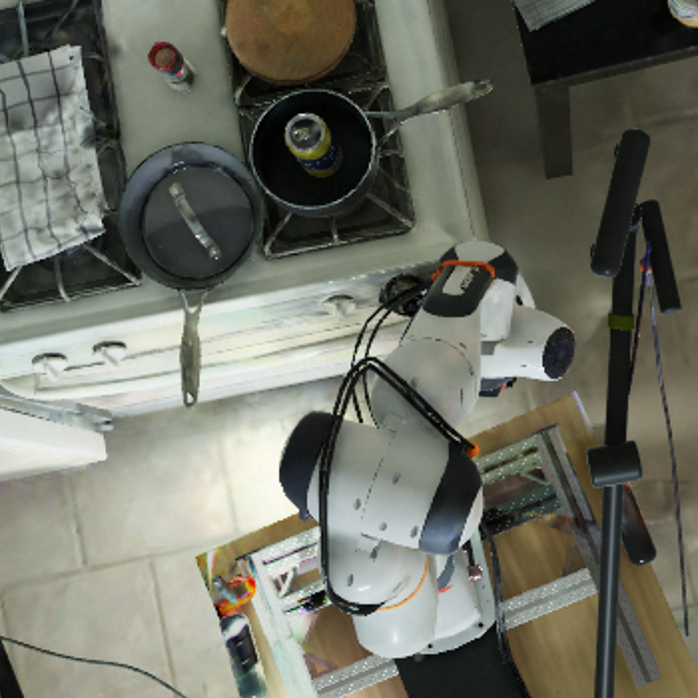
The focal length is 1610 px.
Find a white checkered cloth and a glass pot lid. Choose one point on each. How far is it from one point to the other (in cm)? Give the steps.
White checkered cloth: pixel (58, 202), depth ≈ 225.6 cm
Glass pot lid: pixel (186, 236), depth ≈ 225.2 cm
Offset across the image ≈ 18.5 cm
Depth offset = 225.6 - 225.2 = 0.4 cm
Total distance = √(offset across the image² + depth offset²) = √(18.5² + 0.4²) = 18.5 cm
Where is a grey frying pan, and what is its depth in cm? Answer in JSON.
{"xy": [136, 190], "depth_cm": 226.7}
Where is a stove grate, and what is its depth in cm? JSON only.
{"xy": [22, 26], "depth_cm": 229.6}
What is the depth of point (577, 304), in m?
3.12
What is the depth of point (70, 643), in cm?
315.7
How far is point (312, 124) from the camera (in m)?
2.09
